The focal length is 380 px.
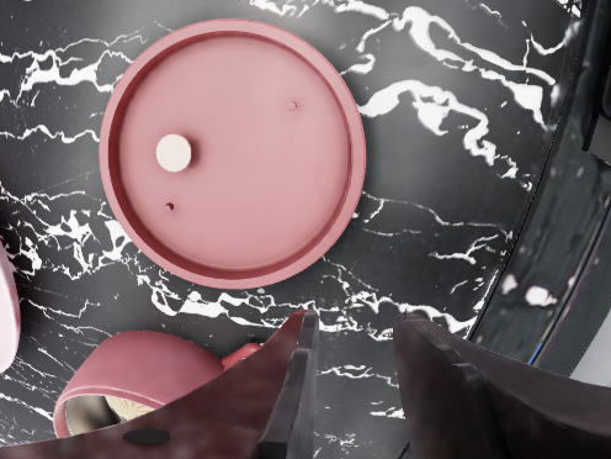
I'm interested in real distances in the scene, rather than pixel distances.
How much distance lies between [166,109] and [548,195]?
234mm

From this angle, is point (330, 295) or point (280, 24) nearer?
point (280, 24)

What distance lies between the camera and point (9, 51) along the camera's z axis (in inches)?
6.84

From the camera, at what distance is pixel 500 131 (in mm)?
188

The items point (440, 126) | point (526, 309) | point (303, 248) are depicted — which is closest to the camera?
point (440, 126)

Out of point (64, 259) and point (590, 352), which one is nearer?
point (64, 259)

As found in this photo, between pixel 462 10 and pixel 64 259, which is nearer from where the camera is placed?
pixel 462 10

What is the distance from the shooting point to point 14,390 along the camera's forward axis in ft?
0.917

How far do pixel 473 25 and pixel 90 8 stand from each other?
0.708ft

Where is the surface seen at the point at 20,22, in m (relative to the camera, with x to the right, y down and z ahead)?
(-0.185, -0.134, 0.168)

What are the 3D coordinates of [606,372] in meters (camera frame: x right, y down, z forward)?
(0.282, 0.132, 0.254)

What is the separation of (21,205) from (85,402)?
15.4 centimetres

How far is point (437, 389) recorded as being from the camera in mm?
63

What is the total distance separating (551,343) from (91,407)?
0.368 meters

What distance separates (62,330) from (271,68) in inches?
9.64

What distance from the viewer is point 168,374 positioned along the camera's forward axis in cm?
20.4

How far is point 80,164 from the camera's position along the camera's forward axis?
0.201 m

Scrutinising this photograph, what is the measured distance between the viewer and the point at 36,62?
178 mm

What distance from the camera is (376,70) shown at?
18.0 cm

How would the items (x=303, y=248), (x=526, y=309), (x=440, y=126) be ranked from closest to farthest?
(x=440, y=126)
(x=303, y=248)
(x=526, y=309)

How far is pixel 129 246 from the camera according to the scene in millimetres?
218

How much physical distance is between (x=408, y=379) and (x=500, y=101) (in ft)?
0.551

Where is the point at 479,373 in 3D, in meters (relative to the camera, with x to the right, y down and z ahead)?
(0.026, 0.022, 0.050)
